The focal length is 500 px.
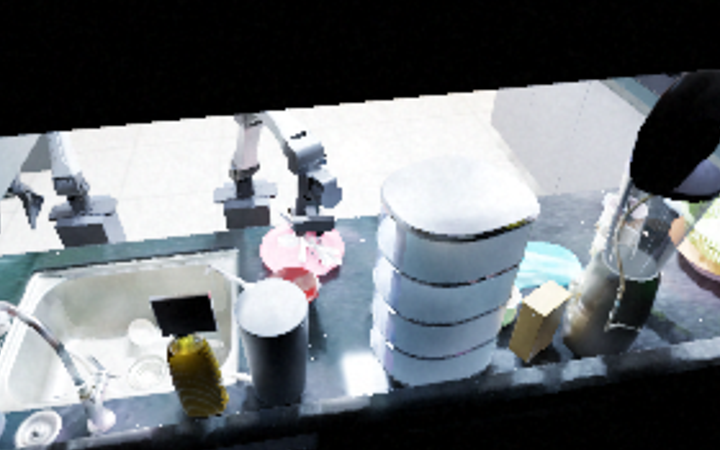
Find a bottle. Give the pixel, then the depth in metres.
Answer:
(189, 353), 0.860 metres

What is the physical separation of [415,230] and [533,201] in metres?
0.208

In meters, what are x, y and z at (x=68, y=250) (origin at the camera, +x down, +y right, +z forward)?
(0.068, -0.834, 1.320)

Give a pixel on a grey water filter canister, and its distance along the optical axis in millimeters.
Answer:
(289, 356), 914 millimeters

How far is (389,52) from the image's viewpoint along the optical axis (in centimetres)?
48.2

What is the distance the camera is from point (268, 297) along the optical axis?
2.996ft

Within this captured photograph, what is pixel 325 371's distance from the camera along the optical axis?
109.1 cm

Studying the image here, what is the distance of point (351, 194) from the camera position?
293.1cm

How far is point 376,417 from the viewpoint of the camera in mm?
966

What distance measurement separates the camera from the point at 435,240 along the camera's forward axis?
794 mm

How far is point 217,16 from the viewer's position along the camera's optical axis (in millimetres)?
422

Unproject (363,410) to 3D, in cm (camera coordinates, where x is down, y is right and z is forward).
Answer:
(34.2, -1.1, 97.6)

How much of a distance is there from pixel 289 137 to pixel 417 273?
424 mm

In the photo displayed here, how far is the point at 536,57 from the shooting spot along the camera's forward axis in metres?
0.520

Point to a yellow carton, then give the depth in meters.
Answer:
[523,345], 1.116 meters
